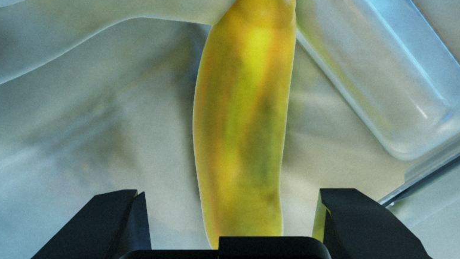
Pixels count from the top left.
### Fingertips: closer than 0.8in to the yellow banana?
no

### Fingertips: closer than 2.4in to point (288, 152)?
yes

